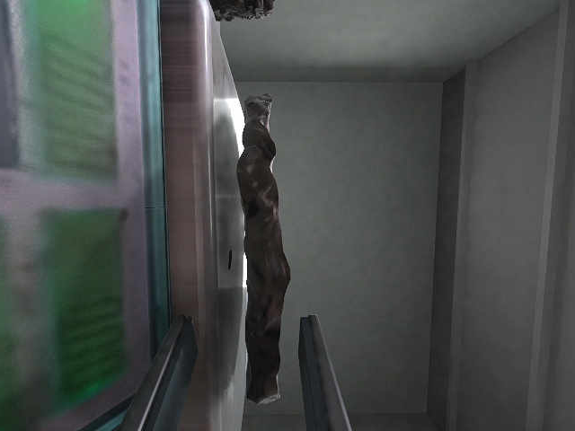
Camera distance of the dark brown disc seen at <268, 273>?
0.090 meters
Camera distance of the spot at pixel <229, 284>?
0.175 meters
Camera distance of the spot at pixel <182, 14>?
0.114 meters
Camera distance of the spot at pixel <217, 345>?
0.134 meters
